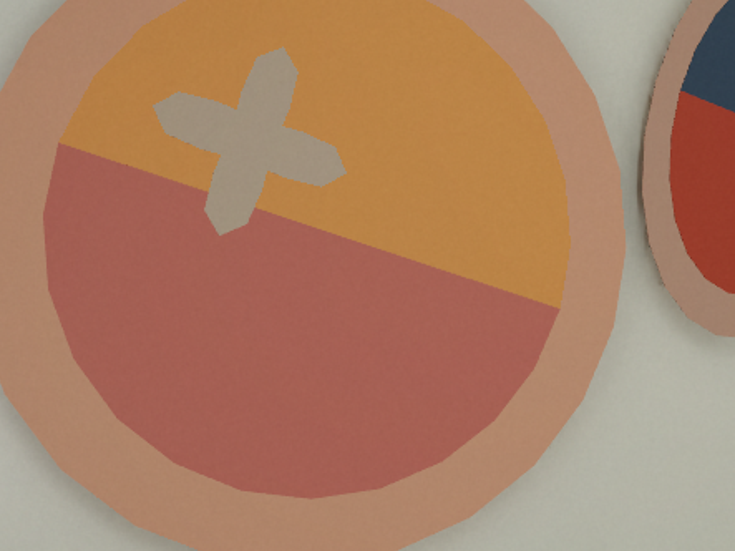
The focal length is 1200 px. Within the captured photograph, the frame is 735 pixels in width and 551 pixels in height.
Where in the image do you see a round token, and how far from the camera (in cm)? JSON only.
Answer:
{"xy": [301, 256], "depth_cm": 12.8}

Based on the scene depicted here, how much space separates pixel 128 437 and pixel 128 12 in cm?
4.3

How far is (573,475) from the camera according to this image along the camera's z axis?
0.452ft

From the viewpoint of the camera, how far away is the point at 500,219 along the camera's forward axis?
13.3cm

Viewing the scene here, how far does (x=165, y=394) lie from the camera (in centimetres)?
12.5

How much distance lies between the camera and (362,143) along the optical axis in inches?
5.09

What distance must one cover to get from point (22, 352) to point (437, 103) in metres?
0.05

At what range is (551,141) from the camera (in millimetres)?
134

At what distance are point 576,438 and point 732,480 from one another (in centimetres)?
2.1

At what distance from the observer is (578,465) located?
0.14m

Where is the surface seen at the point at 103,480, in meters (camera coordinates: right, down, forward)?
(-0.026, 0.020, 0.124)

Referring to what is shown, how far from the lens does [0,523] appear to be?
0.12 metres

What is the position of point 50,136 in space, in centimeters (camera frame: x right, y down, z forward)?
(-3.1, -1.4, 12.3)

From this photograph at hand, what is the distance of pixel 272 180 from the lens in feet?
0.42

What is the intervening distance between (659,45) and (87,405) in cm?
7.6
